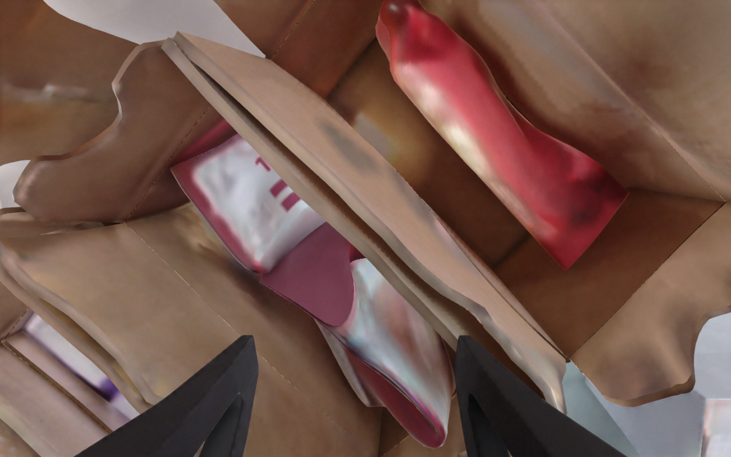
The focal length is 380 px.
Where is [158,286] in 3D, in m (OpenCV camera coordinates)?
(-0.109, 0.031, 0.203)

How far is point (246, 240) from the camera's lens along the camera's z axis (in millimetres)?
226

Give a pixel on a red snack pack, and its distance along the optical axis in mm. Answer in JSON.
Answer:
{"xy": [440, 89], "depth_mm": 198}

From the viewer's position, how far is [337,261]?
0.704 ft

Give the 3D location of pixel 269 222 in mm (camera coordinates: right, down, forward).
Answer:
(-58, -4, 232)

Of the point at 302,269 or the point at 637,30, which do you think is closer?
the point at 637,30

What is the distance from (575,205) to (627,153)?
0.158ft

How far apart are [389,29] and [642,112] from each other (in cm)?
12.3

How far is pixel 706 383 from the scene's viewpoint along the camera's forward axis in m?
0.21

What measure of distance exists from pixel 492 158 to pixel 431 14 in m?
0.08

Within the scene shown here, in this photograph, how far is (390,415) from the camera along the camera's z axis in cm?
26.3

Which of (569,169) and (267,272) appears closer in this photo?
(569,169)

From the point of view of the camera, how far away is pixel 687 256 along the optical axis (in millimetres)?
178

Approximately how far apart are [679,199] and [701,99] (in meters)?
0.08

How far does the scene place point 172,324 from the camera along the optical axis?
0.631ft

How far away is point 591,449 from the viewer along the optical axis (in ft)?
0.20

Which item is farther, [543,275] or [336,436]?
[543,275]

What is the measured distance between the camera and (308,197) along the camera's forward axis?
5.52 inches
